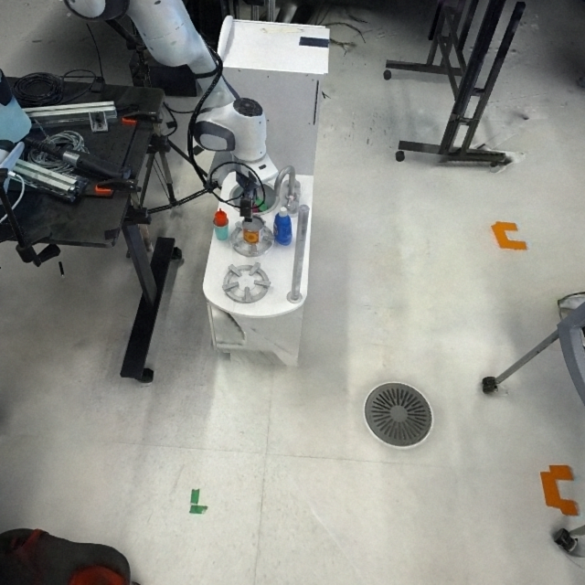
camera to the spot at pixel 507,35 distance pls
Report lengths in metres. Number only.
2.01
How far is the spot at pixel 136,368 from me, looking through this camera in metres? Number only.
1.75
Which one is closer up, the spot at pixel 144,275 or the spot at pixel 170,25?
spot at pixel 170,25
